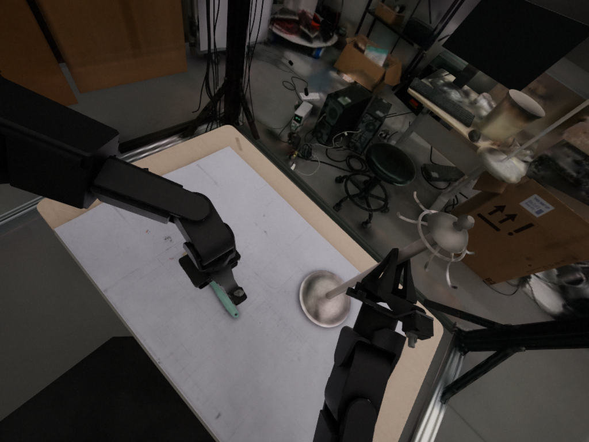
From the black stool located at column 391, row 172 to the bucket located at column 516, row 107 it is 68.5 cm.
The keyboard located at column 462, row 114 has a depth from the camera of 140.4 cm.
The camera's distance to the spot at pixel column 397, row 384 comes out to 61.6 cm.
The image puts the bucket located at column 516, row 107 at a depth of 123.6 cm.
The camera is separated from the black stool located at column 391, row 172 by 131.8 cm.
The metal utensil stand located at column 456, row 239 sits 29.7 cm from the camera.
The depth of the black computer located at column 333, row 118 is 173.3 cm.
